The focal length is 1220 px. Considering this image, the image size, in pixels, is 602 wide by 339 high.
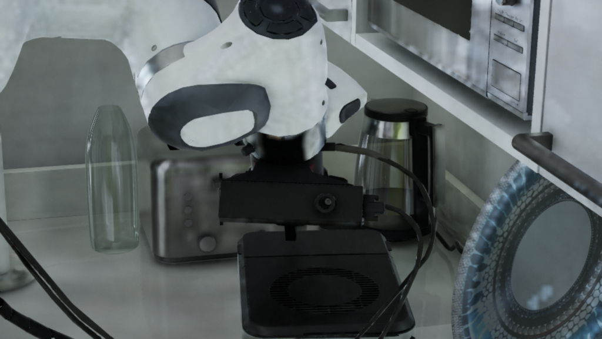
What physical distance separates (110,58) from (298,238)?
1104 mm

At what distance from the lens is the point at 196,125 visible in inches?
43.18

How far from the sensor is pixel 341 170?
101.43 inches

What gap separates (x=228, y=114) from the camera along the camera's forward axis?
1.09 m

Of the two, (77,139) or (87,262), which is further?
(77,139)

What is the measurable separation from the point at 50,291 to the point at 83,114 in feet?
4.99

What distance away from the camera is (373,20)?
160.3 cm

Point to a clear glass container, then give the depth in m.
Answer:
[105, 192], 2.217 m

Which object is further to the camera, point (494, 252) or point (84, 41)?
point (84, 41)

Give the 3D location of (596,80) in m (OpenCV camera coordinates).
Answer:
(0.248, -0.075, 1.026)

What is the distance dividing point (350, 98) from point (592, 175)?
274 millimetres

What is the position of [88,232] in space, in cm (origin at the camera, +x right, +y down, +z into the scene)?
(-41.3, 12.2, 237.1)

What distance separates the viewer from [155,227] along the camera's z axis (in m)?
2.21

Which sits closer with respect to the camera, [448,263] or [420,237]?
[420,237]

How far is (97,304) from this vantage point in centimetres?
205.2

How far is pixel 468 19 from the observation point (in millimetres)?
1303

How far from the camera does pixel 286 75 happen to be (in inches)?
43.20

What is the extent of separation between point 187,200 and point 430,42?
867 millimetres
